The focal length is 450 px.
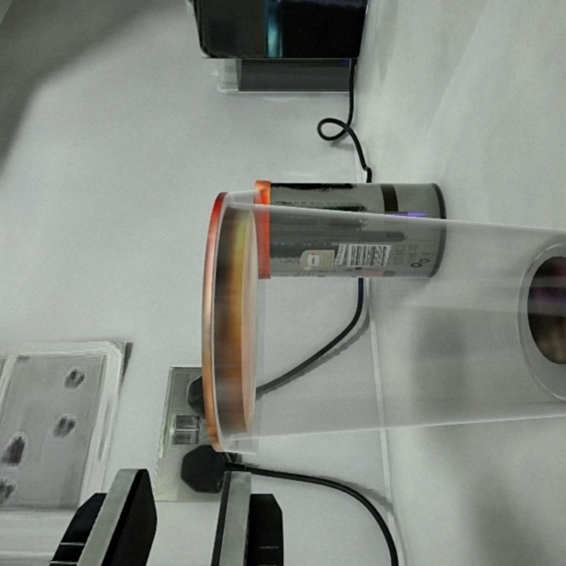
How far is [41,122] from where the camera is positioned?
29.16 inches

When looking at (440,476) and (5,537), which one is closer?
(440,476)

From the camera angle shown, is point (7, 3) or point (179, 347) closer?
point (179, 347)

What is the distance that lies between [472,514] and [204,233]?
18.79 inches

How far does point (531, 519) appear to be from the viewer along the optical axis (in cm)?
20.5

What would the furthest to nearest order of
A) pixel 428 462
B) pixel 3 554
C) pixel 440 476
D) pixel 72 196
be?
pixel 72 196 → pixel 3 554 → pixel 428 462 → pixel 440 476

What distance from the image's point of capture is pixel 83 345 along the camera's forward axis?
551 millimetres

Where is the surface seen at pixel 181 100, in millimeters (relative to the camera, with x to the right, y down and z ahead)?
(-172, -310, 765)

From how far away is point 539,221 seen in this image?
0.199 meters

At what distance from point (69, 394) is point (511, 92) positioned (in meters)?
0.523

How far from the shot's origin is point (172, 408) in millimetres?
517

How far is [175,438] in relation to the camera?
49.9cm

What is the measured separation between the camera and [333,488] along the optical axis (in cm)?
45.8

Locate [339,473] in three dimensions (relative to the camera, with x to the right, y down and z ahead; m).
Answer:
(0.060, 0.205, 0.486)

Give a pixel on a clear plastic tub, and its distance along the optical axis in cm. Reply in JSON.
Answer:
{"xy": [375, 320], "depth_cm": 13.9}

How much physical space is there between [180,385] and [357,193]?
1.074ft

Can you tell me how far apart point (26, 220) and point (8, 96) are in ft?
0.917

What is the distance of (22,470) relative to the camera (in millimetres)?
487
